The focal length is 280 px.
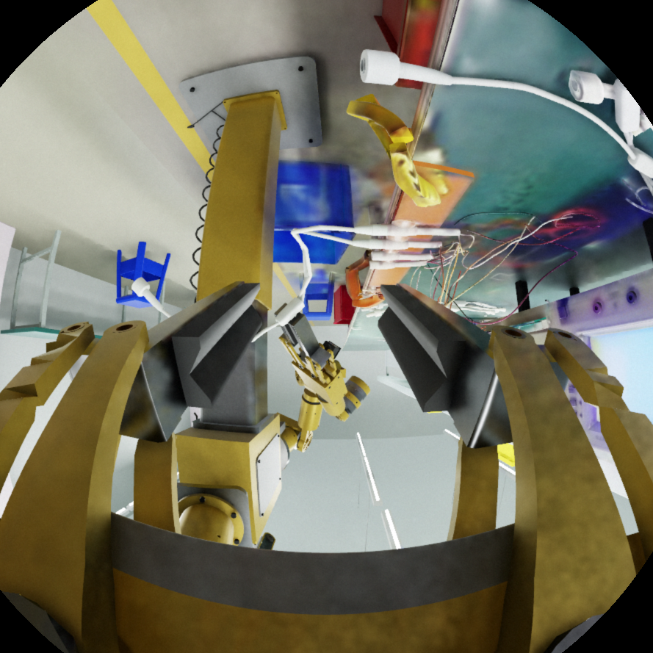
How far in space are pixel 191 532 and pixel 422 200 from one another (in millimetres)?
489

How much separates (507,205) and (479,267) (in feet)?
0.661

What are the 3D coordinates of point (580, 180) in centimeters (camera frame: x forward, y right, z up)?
(14.3, 22.1, 12.8)

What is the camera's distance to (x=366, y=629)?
1.0 cm

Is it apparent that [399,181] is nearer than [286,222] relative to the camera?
Yes

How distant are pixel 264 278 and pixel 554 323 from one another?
594 millimetres

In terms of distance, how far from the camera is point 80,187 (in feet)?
3.045

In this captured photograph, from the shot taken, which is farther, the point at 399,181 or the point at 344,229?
the point at 344,229

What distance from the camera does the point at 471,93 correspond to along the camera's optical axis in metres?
0.102

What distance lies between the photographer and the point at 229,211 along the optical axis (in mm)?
623

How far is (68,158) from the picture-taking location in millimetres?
698

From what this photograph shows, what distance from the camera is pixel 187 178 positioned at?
113.5 cm

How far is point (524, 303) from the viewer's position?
0.435 meters

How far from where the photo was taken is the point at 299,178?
1101mm

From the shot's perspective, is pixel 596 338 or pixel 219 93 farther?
pixel 219 93

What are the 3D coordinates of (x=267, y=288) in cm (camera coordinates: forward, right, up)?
(68.4, -15.0, 9.7)

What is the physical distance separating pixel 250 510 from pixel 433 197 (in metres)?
0.600
